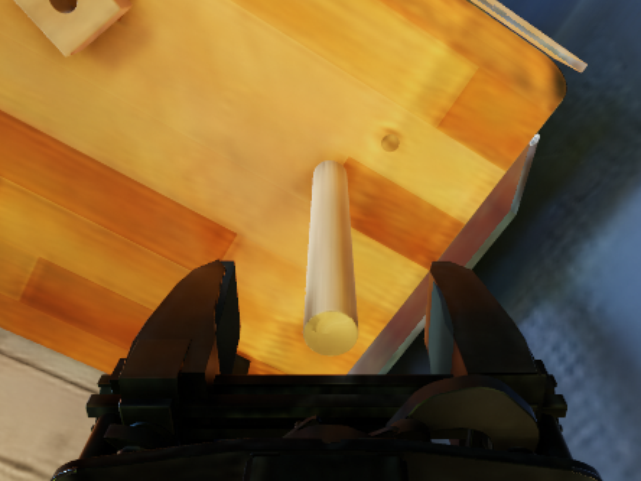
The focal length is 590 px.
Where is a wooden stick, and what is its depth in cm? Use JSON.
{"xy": [332, 295], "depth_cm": 16.2}
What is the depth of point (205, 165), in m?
0.262
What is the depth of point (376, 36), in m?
0.239
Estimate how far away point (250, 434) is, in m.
0.125
